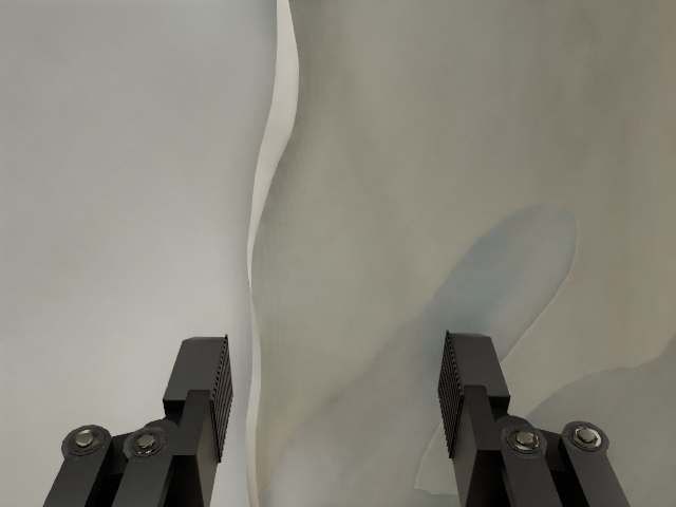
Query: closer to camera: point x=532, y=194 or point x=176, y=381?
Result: point x=176, y=381
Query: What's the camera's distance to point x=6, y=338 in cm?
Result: 19.1 centimeters
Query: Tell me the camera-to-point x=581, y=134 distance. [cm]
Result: 17.3 centimeters
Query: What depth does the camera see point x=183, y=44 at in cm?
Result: 18.6 centimeters
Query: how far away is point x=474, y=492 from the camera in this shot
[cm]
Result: 11.0 centimeters
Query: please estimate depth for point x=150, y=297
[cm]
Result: 18.9 centimeters
